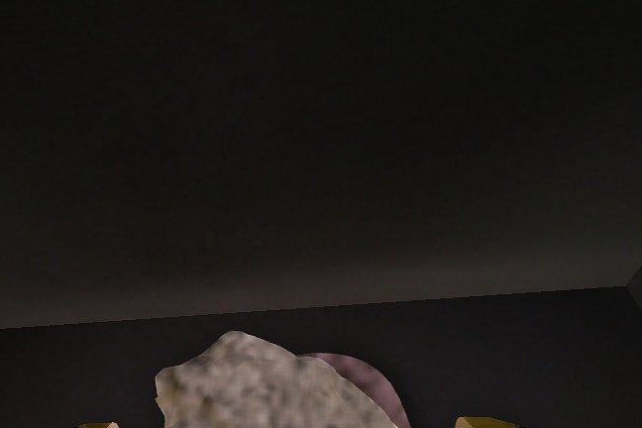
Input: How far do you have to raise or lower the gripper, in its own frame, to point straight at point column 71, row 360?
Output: 11 mm down.
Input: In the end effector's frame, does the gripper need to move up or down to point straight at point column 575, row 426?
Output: Down.
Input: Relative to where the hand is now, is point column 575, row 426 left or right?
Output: Right.
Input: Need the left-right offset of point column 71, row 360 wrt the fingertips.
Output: 58 mm left.
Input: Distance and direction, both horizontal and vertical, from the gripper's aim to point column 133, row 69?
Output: 27 mm left / 66 mm up.
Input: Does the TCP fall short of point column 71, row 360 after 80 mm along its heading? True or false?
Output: False.
